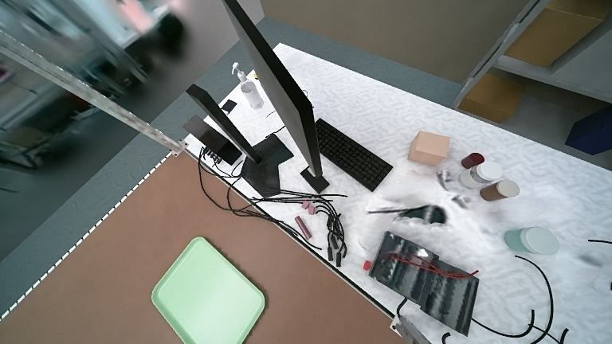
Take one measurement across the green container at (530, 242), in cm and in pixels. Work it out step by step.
Real size ≈ 7.3 cm
Edge pixels: (531, 227), (531, 253)
Size in the image = 253 − 227 = 26 px
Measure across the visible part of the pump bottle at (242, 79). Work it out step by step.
Real size ≈ 22.8 cm
Edge pixels: (233, 63), (260, 108)
Size in the image = √((260 − 233)² + (108 − 63)²) = 52 px
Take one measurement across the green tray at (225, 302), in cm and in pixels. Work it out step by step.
Real size ≈ 38.2 cm
Edge pixels: (169, 267), (245, 338)
Size in the image = √((245 − 169)² + (338 − 267)²) = 104 px
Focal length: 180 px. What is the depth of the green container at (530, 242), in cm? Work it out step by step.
Depth = focal length × real size / size in the image = 180 × 7.3 / 26 = 50.5 cm
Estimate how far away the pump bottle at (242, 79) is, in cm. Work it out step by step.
Depth = focal length × real size / size in the image = 180 × 22.8 / 52 = 78.9 cm
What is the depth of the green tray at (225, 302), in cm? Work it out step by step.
Depth = focal length × real size / size in the image = 180 × 38.2 / 104 = 66.1 cm
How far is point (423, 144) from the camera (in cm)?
65.6
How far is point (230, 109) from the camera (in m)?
0.945
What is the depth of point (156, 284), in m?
0.694
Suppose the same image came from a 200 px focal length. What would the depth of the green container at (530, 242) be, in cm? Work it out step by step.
Depth = focal length × real size / size in the image = 200 × 7.3 / 26 = 56.2 cm
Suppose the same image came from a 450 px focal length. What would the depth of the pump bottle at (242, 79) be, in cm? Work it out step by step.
Depth = focal length × real size / size in the image = 450 × 22.8 / 52 = 197.3 cm
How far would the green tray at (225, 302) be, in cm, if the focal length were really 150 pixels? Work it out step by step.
Depth = focal length × real size / size in the image = 150 × 38.2 / 104 = 55.1 cm
